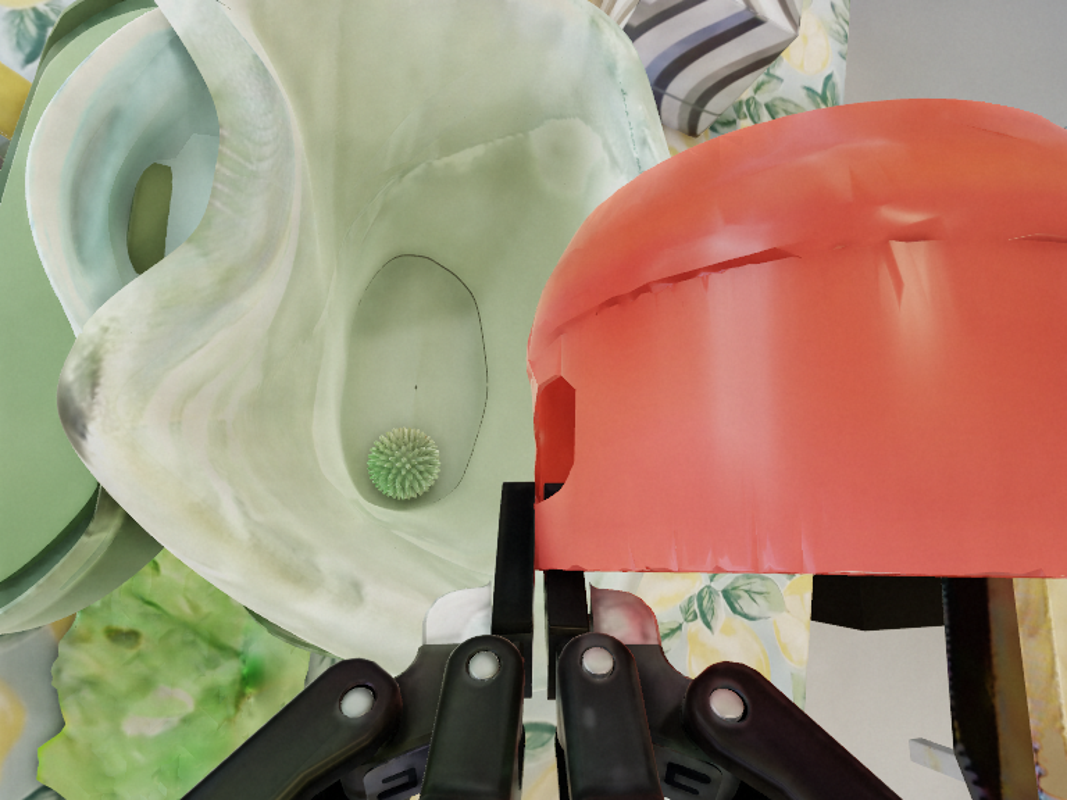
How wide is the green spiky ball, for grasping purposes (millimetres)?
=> 44 millimeters
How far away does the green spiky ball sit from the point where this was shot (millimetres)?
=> 367 millimeters
